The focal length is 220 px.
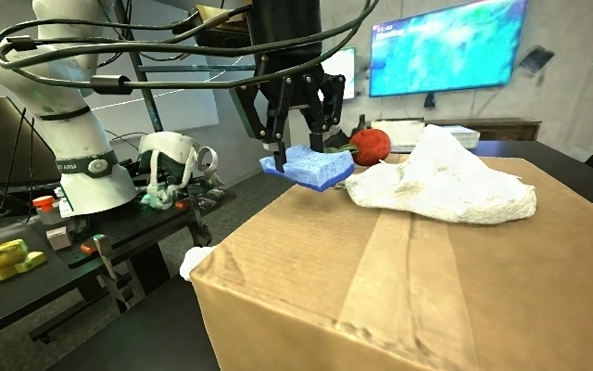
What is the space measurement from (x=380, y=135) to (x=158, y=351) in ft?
1.834

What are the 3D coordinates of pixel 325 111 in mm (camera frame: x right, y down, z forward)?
(39, -98, 291)

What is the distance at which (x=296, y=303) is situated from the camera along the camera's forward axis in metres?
0.152

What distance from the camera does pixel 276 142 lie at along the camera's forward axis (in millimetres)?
247

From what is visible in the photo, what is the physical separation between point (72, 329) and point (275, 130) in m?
1.885

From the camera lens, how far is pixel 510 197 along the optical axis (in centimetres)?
19.9

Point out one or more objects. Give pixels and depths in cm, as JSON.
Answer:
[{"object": "white vr headset", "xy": [181, 164], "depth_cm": 66.8}, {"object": "white towel", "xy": [438, 189], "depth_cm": 22.2}, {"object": "yellow block", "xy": [11, 253], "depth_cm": 44.6}, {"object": "blue sponge", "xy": [308, 168], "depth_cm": 22.4}]

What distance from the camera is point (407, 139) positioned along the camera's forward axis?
160.9 cm

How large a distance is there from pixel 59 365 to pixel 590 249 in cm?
73.9

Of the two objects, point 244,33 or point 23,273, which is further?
point 23,273

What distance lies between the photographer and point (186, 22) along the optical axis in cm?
23.8

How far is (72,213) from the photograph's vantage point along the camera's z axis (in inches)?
21.90

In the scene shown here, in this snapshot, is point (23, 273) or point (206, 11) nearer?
point (206, 11)

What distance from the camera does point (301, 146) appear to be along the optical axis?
0.304 m

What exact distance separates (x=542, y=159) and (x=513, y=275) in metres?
1.508

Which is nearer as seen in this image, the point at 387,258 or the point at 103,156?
the point at 387,258

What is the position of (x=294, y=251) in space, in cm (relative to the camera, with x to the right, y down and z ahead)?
(-0.2, 6.2, 20.5)

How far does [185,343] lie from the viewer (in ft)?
1.316
